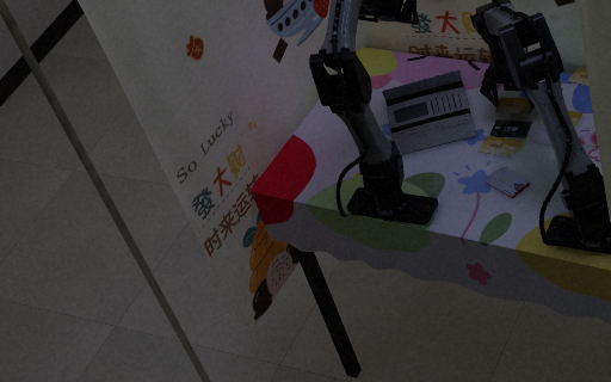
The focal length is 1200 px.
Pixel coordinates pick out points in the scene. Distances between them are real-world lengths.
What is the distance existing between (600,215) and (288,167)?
80.5 cm

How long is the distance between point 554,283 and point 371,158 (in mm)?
456

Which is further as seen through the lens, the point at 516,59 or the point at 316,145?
the point at 316,145

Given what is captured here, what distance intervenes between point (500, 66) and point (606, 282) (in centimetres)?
54.7

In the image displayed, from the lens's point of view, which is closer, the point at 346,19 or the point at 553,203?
the point at 346,19

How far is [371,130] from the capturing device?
245.0 cm

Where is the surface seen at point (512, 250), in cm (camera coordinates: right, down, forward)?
(42.4, 12.1, 246.3)

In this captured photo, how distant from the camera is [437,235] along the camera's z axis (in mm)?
2564

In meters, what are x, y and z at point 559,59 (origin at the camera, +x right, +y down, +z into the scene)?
(0.493, -0.256, 2.335)

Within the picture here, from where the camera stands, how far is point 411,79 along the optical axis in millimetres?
2961

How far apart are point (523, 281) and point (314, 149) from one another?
0.630 m

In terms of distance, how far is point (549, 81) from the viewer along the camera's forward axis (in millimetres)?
2319

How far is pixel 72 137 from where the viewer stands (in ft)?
8.320

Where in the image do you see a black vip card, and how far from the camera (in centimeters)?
[524, 127], 271.4 centimeters

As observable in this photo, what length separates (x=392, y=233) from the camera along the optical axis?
2645mm

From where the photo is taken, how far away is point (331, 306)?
310.9cm

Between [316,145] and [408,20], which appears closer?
[408,20]

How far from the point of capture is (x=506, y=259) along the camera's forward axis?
2.495 meters

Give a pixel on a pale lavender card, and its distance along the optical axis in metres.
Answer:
(510, 183), 2.593 metres

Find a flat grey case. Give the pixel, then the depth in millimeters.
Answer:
(443, 94), 2866 millimeters
